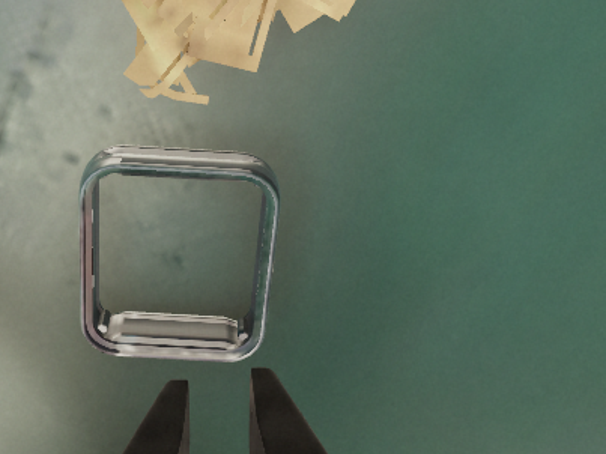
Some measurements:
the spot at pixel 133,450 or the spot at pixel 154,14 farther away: the spot at pixel 154,14
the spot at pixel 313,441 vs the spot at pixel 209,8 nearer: the spot at pixel 313,441
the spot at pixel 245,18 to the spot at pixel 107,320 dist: 0.08 metres
